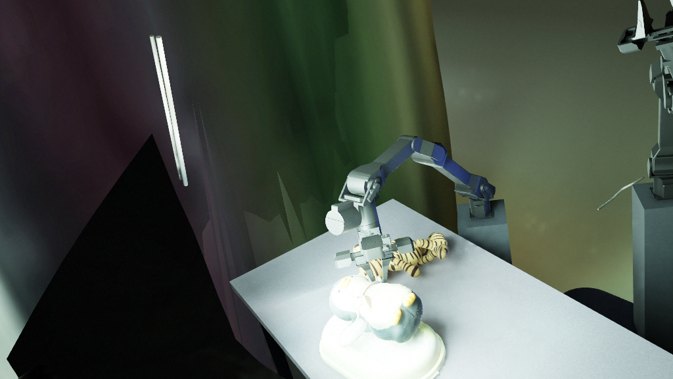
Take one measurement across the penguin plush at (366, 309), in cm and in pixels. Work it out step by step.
True span ≈ 20.5 cm
Edges: (333, 312), (422, 305)
Span in the image = √((422 - 333)² + (312 - 305)²) = 89 px
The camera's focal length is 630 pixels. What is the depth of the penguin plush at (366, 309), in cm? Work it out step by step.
Depth = focal length × true span / span in the image = 630 × 20.5 / 89 = 145.1 cm
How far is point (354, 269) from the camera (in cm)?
176.4
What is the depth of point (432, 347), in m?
1.36
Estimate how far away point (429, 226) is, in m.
1.87
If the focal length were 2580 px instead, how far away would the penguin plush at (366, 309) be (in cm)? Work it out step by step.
Depth = focal length × true span / span in the image = 2580 × 20.5 / 89 = 594.3 cm
